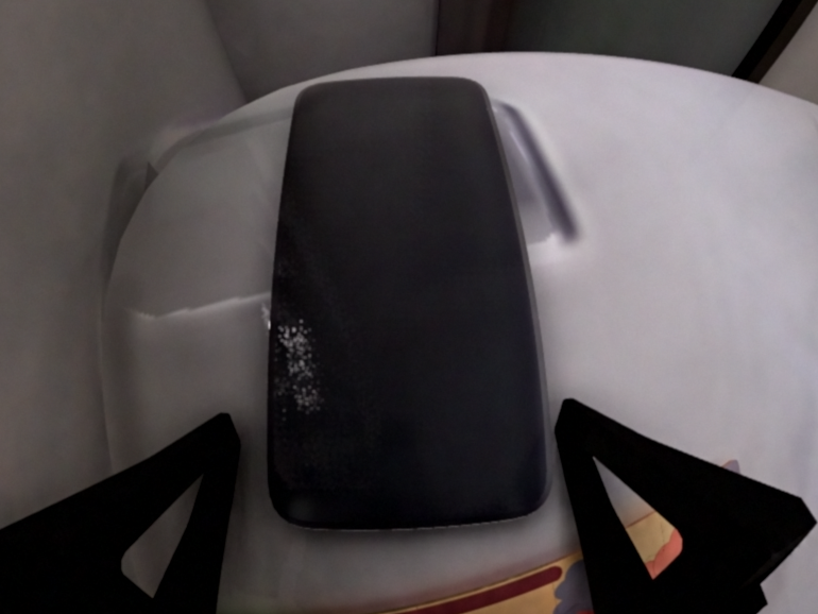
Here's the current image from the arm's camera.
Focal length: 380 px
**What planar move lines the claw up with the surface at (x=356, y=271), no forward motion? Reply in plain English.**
The gripper is lined up with the surface at (x=356, y=271) once it moves 1.2 cm left and 3.6 cm up.

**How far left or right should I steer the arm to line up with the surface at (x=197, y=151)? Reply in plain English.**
The horizontal offset in the image from the tool tip to the surface at (x=197, y=151) is 9.1 cm left.

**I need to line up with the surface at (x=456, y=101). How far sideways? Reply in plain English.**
To be in line with the surface at (x=456, y=101), the fingertips should slide 2.6 cm right.

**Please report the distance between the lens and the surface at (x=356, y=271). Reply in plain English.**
Along the camera's viewing axis, the surface at (x=356, y=271) is 11.7 cm out.

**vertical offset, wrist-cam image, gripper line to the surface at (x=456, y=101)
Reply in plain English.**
Relative to where the jaws point in the wrist view, the surface at (x=456, y=101) is 9.2 cm up.

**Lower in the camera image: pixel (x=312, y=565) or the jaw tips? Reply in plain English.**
Pixel (x=312, y=565) is lower in the camera image.

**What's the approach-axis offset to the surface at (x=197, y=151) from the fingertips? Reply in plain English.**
To be level with the surface at (x=197, y=151), the gripper must still advance 9.1 cm.

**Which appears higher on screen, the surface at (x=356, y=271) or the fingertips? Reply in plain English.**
In the picture, the surface at (x=356, y=271) appears higher than the fingertips.

